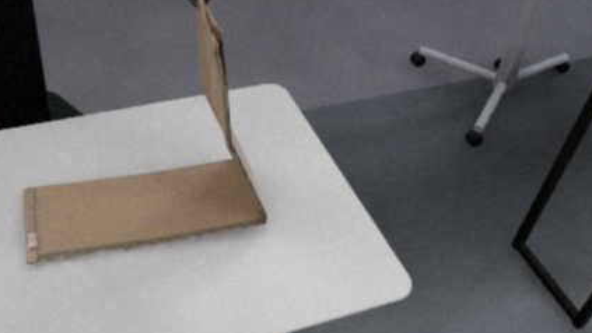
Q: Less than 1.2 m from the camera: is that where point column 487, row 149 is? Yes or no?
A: no
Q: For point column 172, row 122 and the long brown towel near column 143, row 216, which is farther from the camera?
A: point column 172, row 122
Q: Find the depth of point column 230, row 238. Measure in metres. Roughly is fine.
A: 1.2 m
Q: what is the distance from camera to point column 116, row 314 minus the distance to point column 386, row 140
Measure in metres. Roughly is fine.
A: -1.6 m
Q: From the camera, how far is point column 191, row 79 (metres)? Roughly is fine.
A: 2.8 m
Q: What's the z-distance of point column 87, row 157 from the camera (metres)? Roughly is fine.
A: 1.3 m
